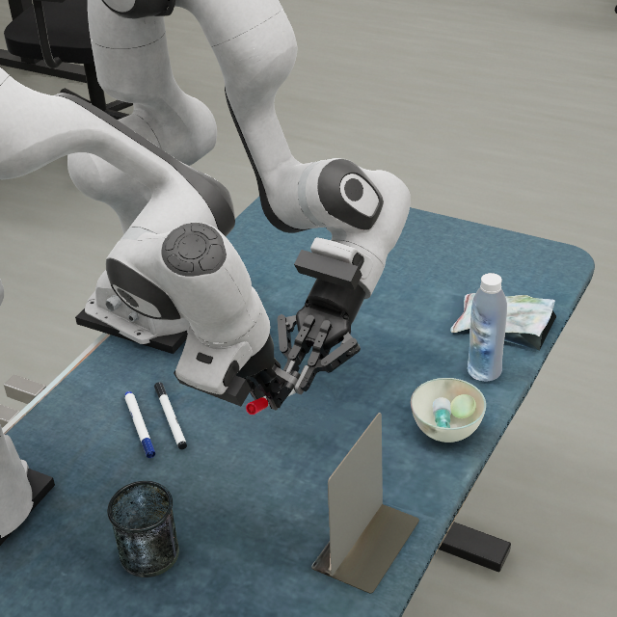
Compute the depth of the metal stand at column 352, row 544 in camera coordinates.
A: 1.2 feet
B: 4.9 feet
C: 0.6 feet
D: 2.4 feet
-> B
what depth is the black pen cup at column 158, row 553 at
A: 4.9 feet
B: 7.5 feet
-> A
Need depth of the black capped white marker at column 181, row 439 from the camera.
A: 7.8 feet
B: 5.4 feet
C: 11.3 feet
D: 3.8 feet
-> B
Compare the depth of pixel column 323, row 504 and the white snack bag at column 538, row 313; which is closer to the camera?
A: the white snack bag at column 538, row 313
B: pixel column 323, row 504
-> B
